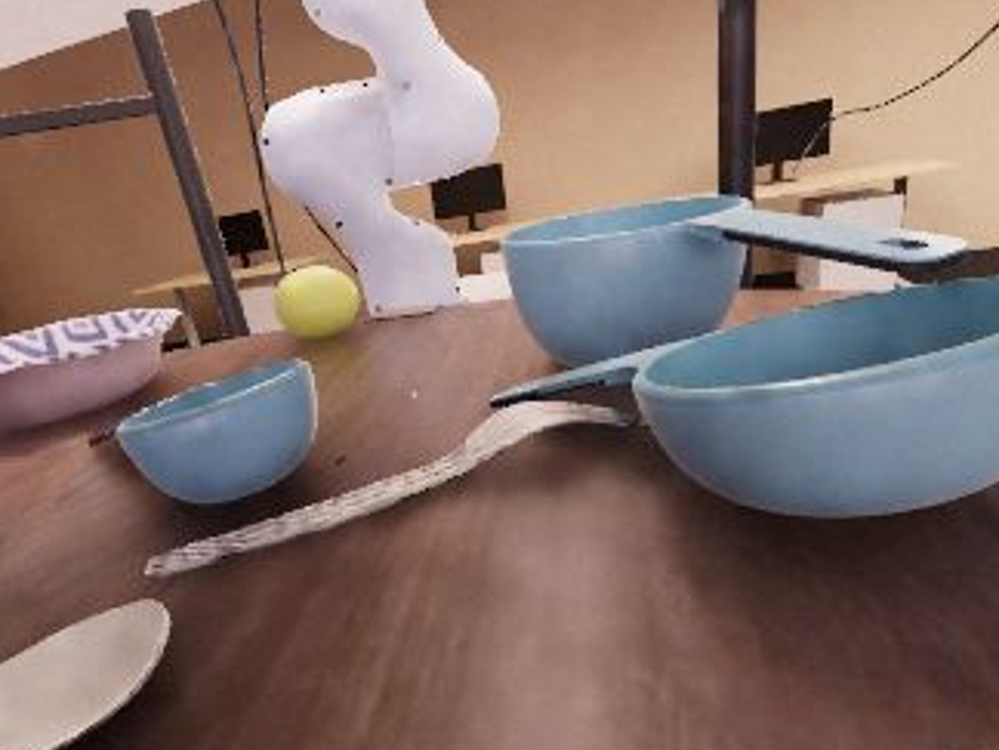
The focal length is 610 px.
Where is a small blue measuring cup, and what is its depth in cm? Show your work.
Location: (245, 452)
Edge pixels: (139, 469), (317, 409)
Size in pixels = √((317 − 139)² + (469 − 409)²) = 188 px
Real size ≈ 5.4 cm
Depth = focal length × real size / size in pixels = 610 × 5.4 / 188 = 17.5 cm
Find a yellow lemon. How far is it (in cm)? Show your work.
Location: (325, 310)
Edge pixels: (271, 300), (356, 300)
Size in pixels = 356 − 271 = 85 px
Real size ≈ 5.5 cm
Depth = focal length × real size / size in pixels = 610 × 5.5 / 85 = 39.5 cm
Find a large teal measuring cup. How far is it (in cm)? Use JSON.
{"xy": [645, 266], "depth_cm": 20.0}
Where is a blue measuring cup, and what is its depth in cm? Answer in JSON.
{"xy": [963, 408], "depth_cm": 9.6}
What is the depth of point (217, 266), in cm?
110.0
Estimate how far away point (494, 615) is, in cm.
12.5
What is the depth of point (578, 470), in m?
0.175
